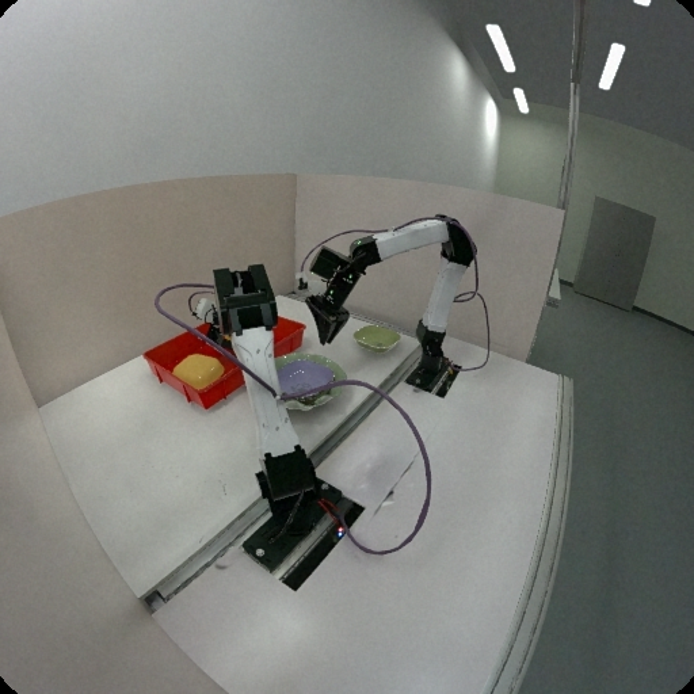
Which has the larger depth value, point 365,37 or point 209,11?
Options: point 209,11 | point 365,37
point 365,37
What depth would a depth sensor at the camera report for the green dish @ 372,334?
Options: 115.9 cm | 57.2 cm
115.9 cm
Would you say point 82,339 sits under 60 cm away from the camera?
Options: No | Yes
No
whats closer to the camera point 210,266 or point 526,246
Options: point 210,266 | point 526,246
point 526,246
